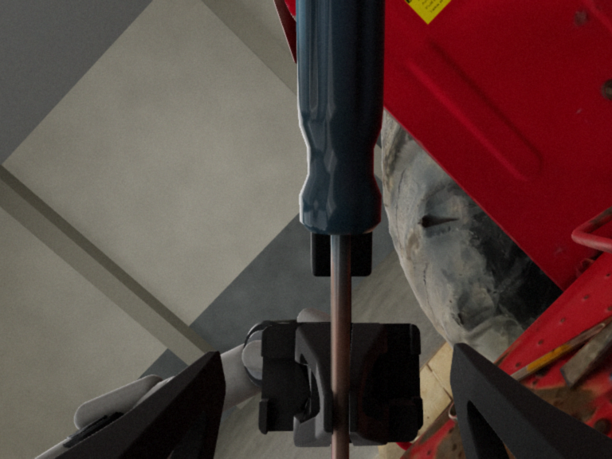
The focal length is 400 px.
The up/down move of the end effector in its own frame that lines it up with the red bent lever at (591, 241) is 0.092 m down.
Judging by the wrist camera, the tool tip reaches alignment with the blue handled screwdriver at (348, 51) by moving up.
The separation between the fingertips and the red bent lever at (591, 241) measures 0.355 m.
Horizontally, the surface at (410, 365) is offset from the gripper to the right.
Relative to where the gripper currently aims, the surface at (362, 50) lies 0.010 m to the right and 0.078 m up.
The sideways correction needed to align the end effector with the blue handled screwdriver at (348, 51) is 0.005 m to the right.
